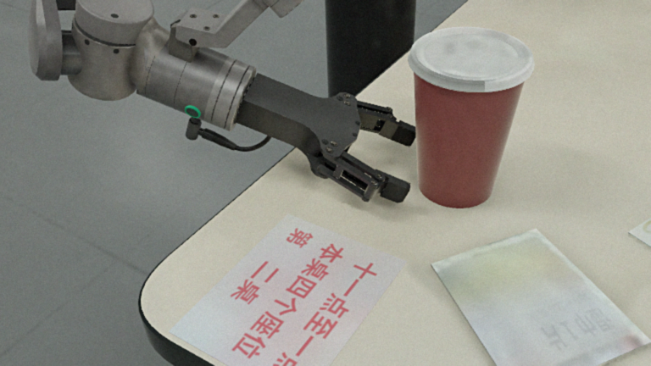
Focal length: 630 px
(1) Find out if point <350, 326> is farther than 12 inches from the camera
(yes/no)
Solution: yes
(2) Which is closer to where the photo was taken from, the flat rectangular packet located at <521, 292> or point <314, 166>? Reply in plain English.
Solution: It's the flat rectangular packet located at <521, 292>.
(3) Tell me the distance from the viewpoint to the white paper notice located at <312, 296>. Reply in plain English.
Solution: Roughly 18 inches from the viewpoint.
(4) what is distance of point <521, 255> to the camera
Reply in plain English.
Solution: Point <521, 255> sits about 18 inches away.
